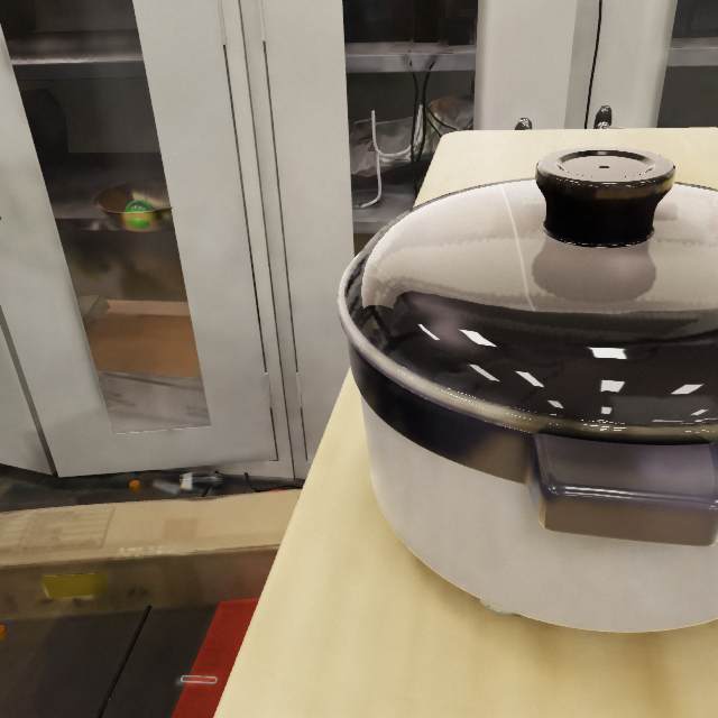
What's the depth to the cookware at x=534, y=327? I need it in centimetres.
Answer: It's about 13.8 cm away.
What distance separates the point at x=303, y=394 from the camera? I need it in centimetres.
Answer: 133.0 cm from the camera.
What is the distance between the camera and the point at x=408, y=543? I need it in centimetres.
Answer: 18.2 cm from the camera.
